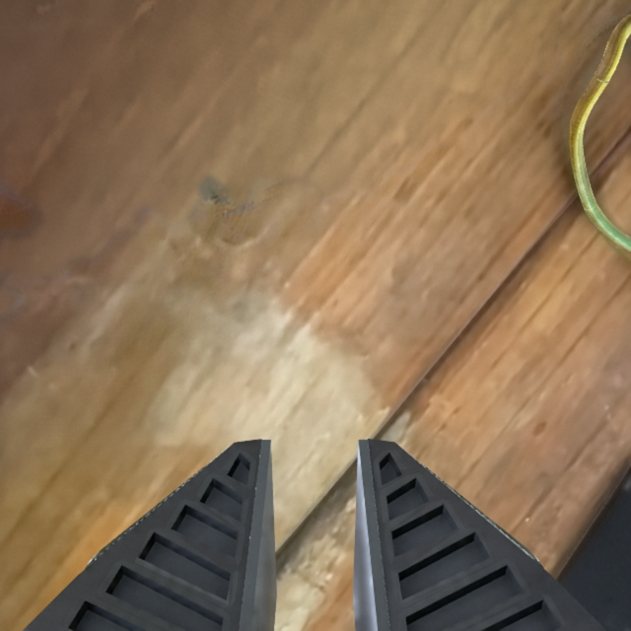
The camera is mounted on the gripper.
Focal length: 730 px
estimated depth of the spot at pixel (468, 483)	0.259 m.
estimated depth of the spot at pixel (333, 429)	0.228 m.
estimated depth of the spot at pixel (137, 599)	0.069 m.
estimated depth of the spot at pixel (553, 94)	0.216 m.
estimated depth of the spot at pixel (421, 455)	0.246 m.
